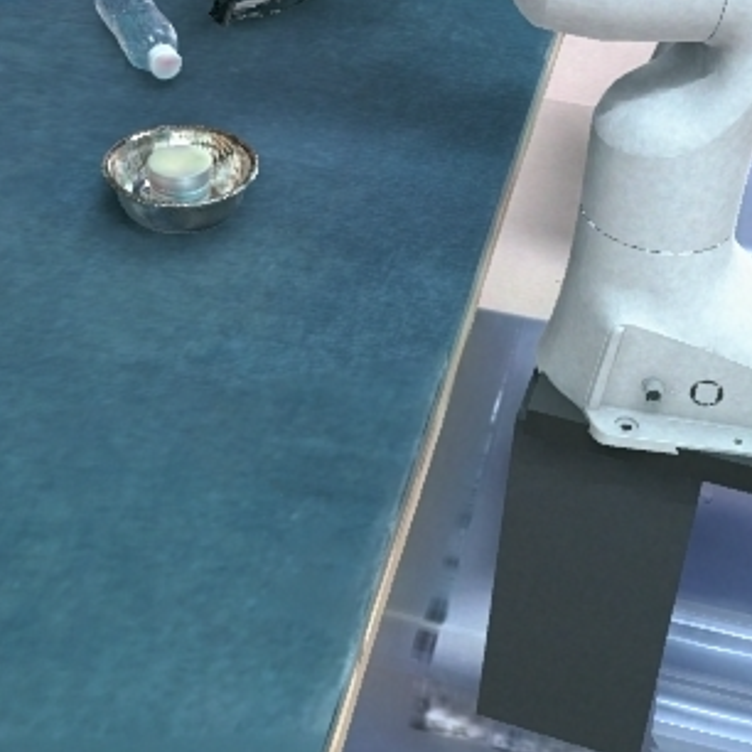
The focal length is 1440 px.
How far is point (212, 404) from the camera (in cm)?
104.7
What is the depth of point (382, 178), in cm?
132.6
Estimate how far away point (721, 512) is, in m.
1.300
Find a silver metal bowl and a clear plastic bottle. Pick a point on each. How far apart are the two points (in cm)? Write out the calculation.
Silver metal bowl: pixel (202, 215), depth ≈ 120.5 cm
Clear plastic bottle: pixel (111, 6), depth ≈ 150.3 cm
Offset in the image plane ≈ 24.9 cm
Depth offset = 150.3 − 120.5 = 29.8 cm
Total distance = √(offset in the image plane² + depth offset²) = √(24.9² + 29.8²) = 38.8 cm
